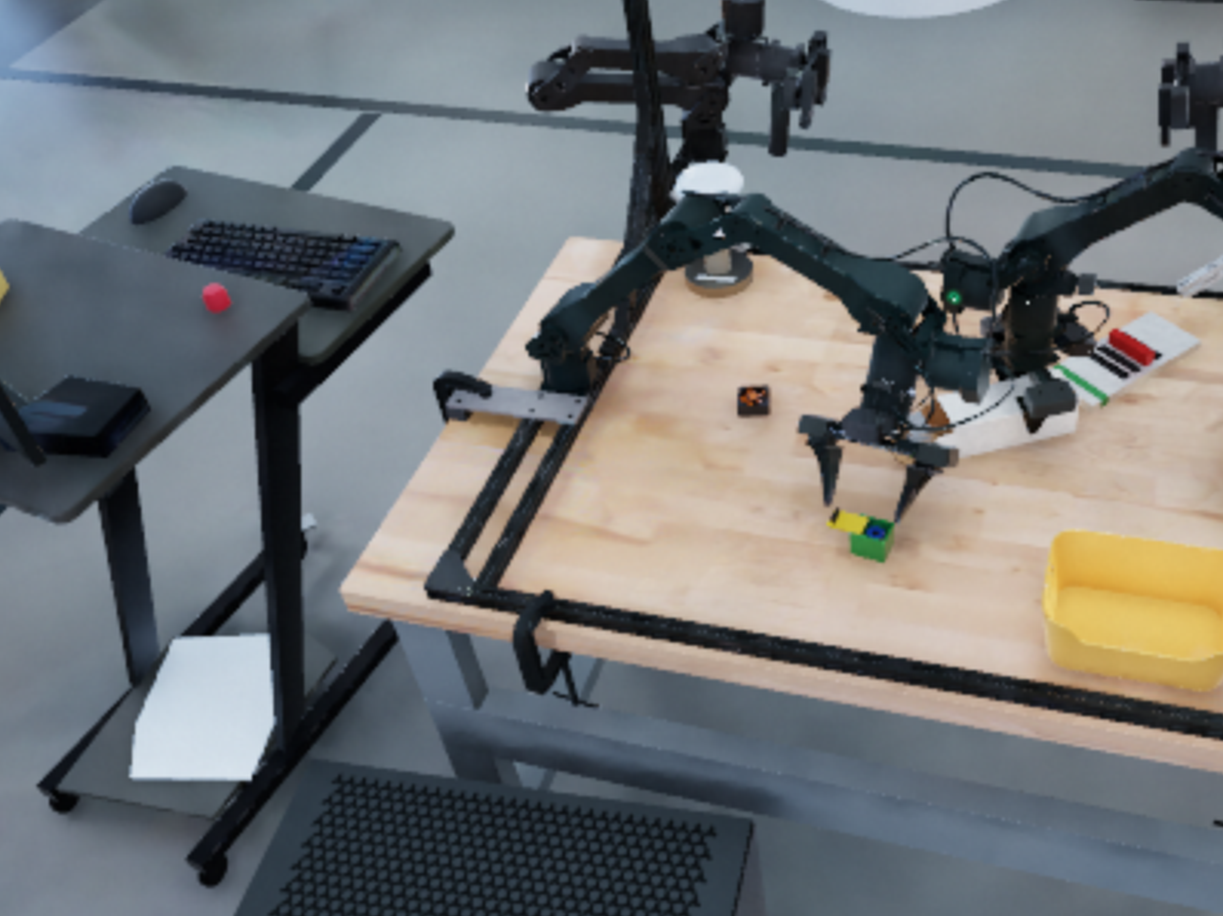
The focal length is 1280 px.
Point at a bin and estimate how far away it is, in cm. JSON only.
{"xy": [1169, 619], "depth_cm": 137.8}
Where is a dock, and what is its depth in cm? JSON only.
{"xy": [102, 410], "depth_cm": 152.5}
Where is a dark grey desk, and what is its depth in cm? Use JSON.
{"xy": [78, 305], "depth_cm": 175.5}
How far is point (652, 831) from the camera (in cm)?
156.7
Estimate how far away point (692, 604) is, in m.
1.458
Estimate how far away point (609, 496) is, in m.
1.596
